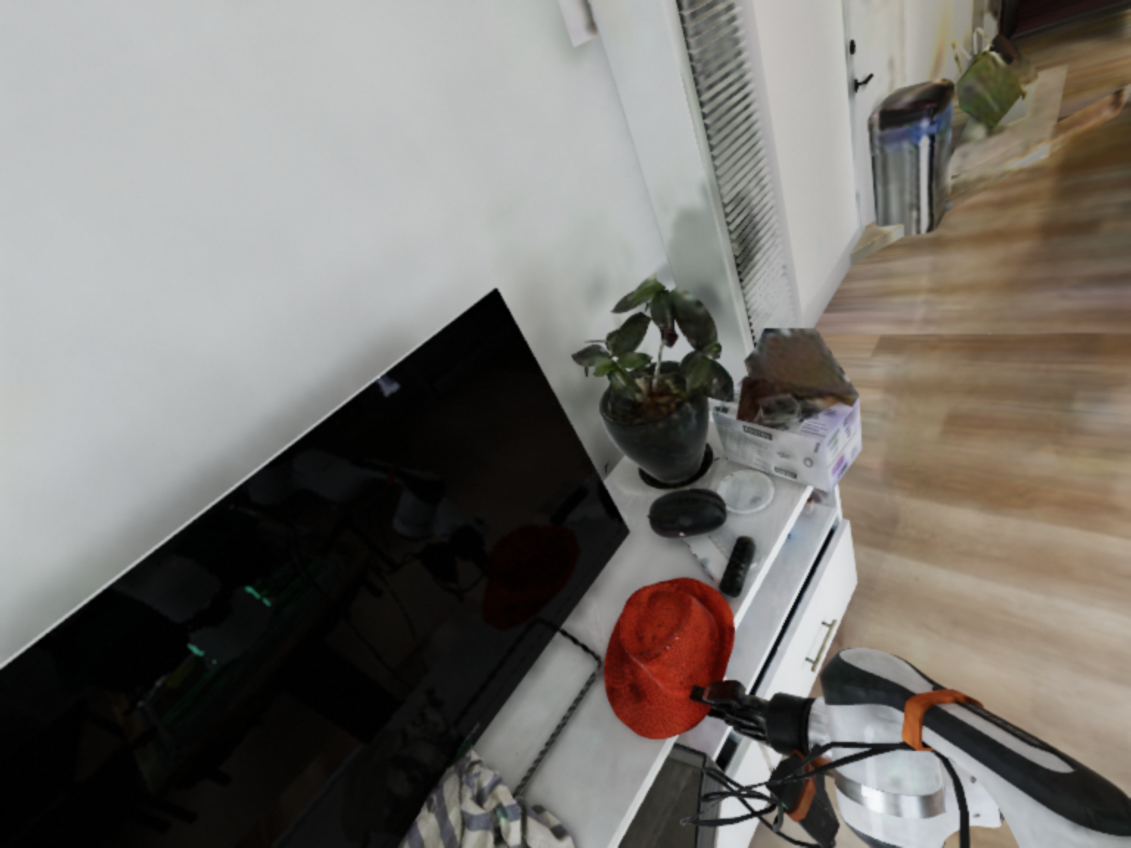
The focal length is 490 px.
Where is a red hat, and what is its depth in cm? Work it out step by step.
Location: (697, 622)
Edges: (641, 735), (693, 578)
Size in the image = √((693 - 641)² + (735 - 578)²) = 165 px
Real size ≈ 27.4 cm
Distance from the camera = focal length · real size / size in the image = 490 · 27.4 / 165 = 81.4 cm
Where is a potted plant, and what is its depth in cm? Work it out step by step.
Location: (672, 443)
Edges: (608, 435), (715, 328)
Size in the image = √((715 - 608)² + (435 - 328)²) = 151 px
Real size ≈ 30.2 cm
Distance from the camera = focal length · real size / size in the image = 490 · 30.2 / 151 = 98.0 cm
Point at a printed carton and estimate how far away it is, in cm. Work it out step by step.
Location: (797, 442)
Edges: (754, 468), (836, 359)
Size in the image = √((836 - 754)² + (468 - 359)²) = 136 px
Real size ≈ 28.0 cm
Distance from the camera = focal length · real size / size in the image = 490 · 28.0 / 136 = 100.9 cm
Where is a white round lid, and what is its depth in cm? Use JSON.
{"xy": [753, 489], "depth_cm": 102.6}
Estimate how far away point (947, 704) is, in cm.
43.5
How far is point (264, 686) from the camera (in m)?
0.587
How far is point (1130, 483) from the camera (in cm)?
131.5
